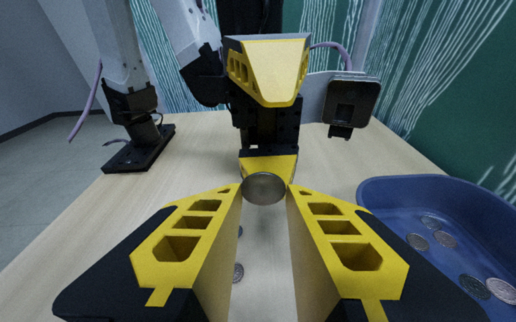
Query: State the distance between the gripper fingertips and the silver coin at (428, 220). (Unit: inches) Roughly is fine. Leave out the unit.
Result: 12
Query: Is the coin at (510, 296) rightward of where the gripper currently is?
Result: yep
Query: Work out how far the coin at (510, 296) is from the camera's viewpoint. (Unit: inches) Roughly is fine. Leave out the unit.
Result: 7
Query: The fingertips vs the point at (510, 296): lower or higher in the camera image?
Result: higher
